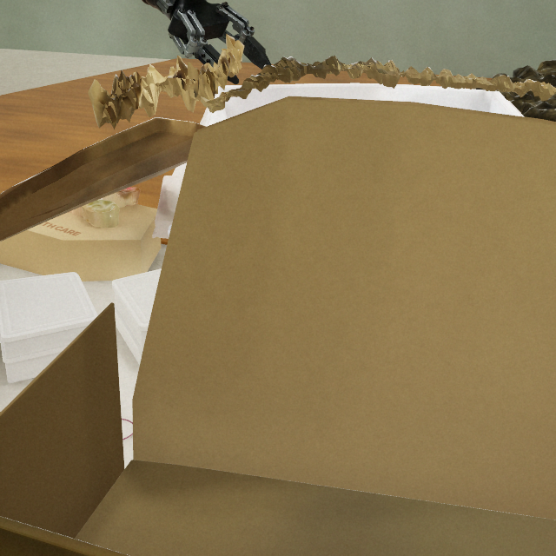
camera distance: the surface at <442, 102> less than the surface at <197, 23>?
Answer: Yes.
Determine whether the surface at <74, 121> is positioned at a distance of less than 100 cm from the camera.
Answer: No.
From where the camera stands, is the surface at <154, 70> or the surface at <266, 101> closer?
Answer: The surface at <154, 70>.
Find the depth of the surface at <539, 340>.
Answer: 48.2 cm.
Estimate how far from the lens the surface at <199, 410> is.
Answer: 51.6 cm.
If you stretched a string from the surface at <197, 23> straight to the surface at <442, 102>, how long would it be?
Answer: 47.0 cm.
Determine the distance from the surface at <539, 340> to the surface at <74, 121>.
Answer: 178.1 cm.
